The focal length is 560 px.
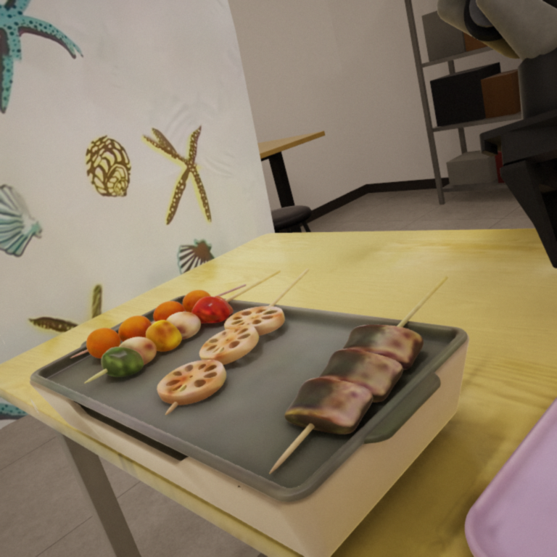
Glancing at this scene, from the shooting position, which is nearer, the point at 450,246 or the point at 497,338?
the point at 497,338

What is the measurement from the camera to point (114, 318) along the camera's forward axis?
2.917 feet

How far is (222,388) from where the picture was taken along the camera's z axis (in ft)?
1.412

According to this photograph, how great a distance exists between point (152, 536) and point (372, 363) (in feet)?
4.423

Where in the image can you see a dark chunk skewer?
[360,373]

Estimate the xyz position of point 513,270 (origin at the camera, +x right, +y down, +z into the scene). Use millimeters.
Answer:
(279, -9, 663)

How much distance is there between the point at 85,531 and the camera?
1581 millimetres

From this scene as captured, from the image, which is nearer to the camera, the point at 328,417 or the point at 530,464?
the point at 328,417

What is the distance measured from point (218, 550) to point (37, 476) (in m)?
0.869

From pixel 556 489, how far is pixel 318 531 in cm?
14.8

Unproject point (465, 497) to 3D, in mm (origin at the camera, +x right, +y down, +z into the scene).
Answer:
(118, 138, 351)

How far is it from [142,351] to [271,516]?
24.1cm

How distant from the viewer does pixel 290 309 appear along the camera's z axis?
52.2cm

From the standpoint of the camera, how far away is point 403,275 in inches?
29.19

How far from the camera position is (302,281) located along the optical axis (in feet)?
2.707

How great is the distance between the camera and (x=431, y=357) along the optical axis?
15.45 inches

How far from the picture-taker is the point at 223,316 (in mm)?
556

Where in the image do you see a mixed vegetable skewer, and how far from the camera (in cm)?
(213,306), 55.3 cm

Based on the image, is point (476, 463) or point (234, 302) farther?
point (234, 302)
